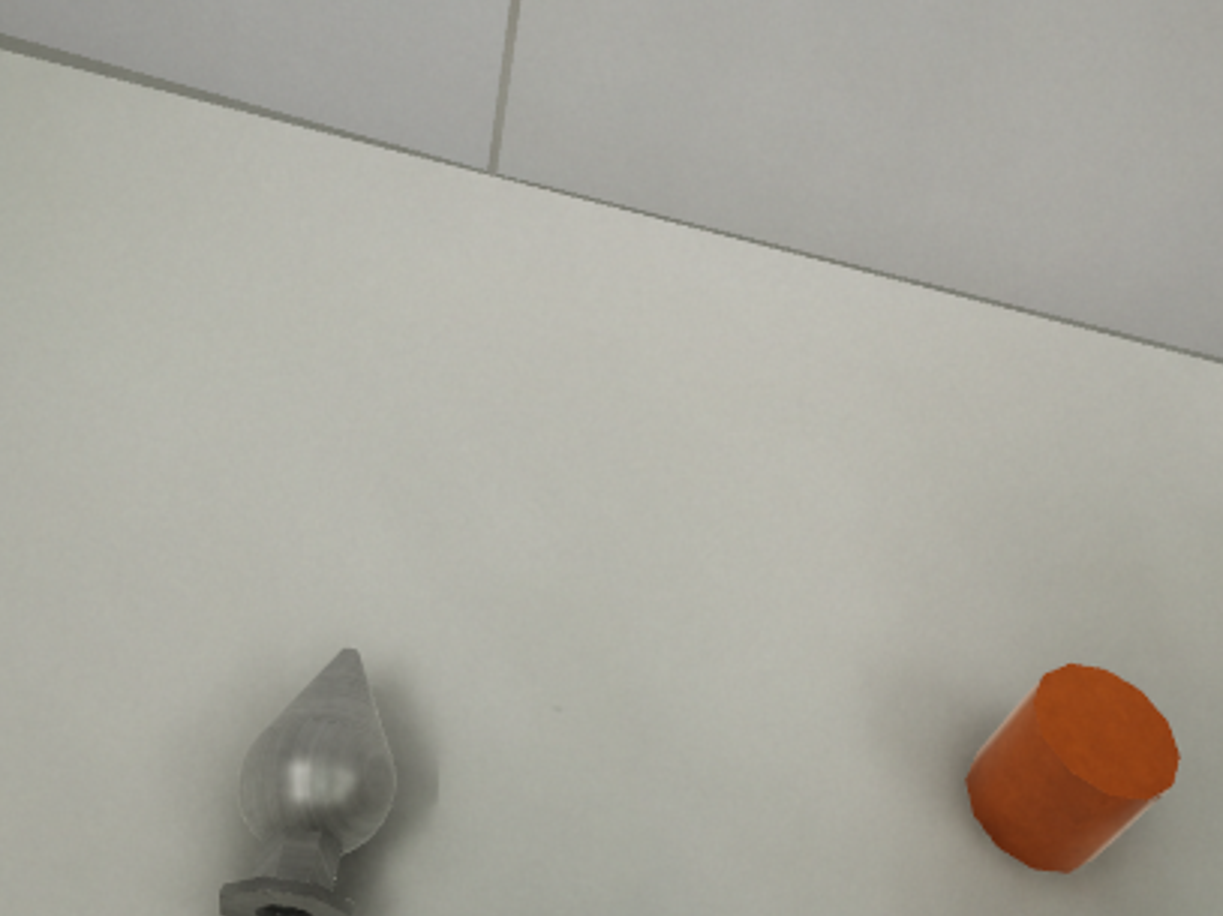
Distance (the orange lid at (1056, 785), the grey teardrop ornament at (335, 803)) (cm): 17.7
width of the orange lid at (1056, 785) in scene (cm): 5.8
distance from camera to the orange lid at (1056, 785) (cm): 32.3
